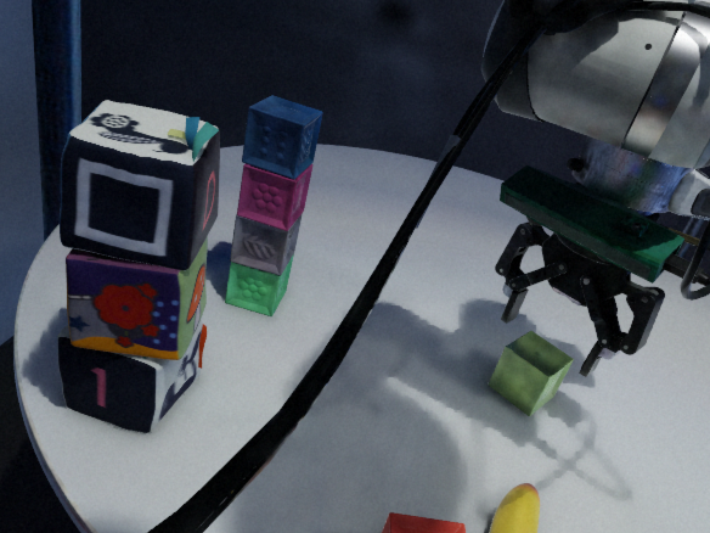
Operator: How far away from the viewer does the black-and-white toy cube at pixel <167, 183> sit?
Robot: 361 mm
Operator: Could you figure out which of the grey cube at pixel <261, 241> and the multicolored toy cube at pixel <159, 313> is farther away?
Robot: the grey cube
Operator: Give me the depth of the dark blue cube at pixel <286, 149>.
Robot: 544 mm
